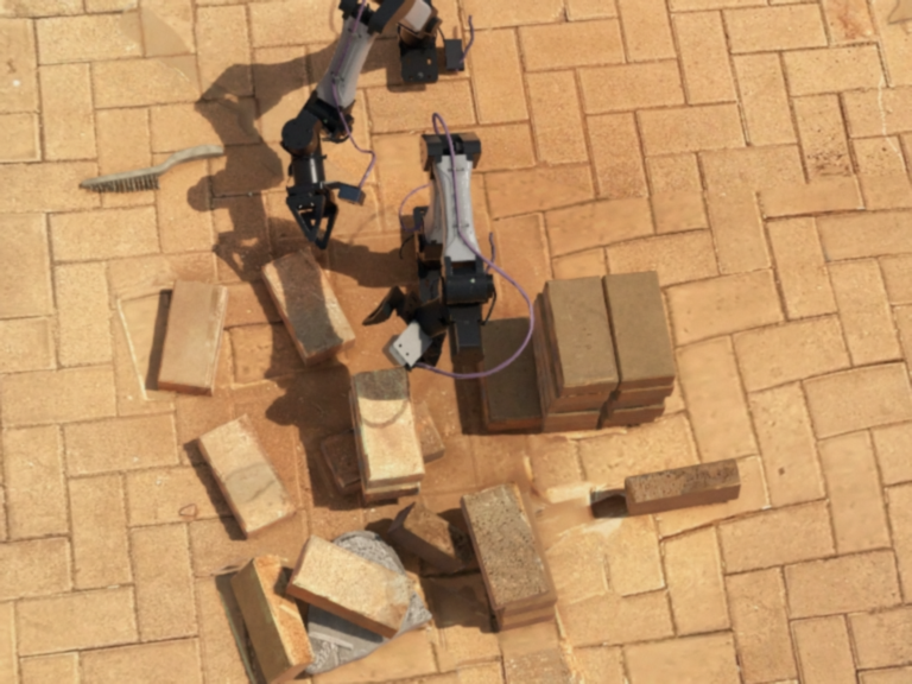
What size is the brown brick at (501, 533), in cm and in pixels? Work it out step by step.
True span ≈ 20.2 cm
Opposite edges: (487, 488), (522, 601)
Span in pixels = √((522 − 487)² + (601 − 488)²) = 118 px
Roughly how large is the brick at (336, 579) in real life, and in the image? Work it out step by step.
True span ≈ 20.1 cm
Opposite edges: (297, 562), (406, 611)
Span in pixels = √((406 − 297)² + (611 − 562)²) = 120 px
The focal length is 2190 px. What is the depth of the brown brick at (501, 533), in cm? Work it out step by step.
Depth = focal length × true span ÷ span in pixels = 2190 × 20.2 ÷ 118 = 374.9 cm
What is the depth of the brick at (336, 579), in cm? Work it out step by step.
Depth = focal length × true span ÷ span in pixels = 2190 × 20.1 ÷ 120 = 366.8 cm
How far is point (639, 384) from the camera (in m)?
3.752
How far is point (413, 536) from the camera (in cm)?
375.0
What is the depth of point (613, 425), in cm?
395.5
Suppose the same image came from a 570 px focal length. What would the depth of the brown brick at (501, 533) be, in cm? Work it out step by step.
Depth = focal length × true span ÷ span in pixels = 570 × 20.2 ÷ 118 = 97.6 cm
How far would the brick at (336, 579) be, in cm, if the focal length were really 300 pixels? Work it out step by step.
Depth = focal length × true span ÷ span in pixels = 300 × 20.1 ÷ 120 = 50.2 cm
